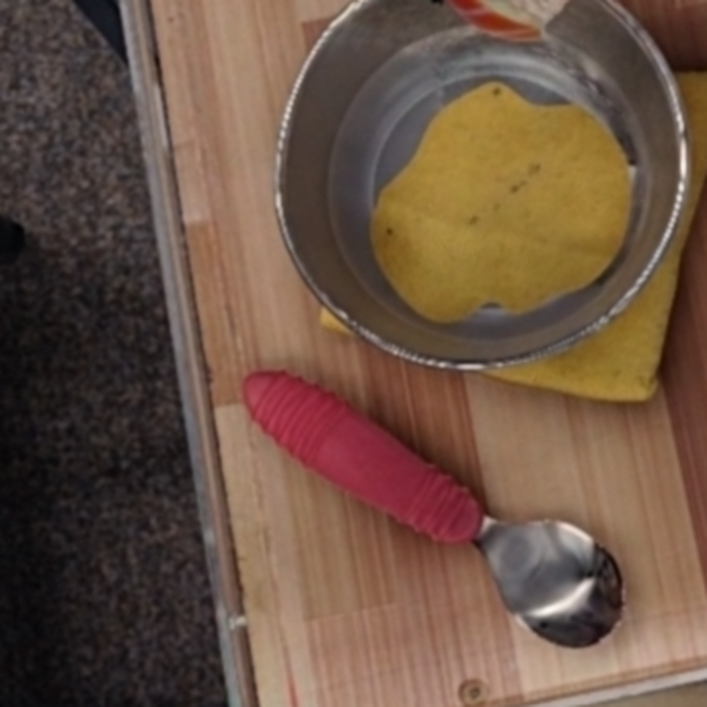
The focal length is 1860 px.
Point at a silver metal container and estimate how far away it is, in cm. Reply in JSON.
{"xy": [344, 140], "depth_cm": 56.6}
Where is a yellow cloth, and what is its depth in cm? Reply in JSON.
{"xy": [475, 192], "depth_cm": 56.8}
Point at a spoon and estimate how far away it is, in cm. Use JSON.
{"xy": [564, 578], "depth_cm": 55.5}
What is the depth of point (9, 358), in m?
1.10
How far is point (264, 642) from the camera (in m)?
0.56
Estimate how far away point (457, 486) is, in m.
0.55
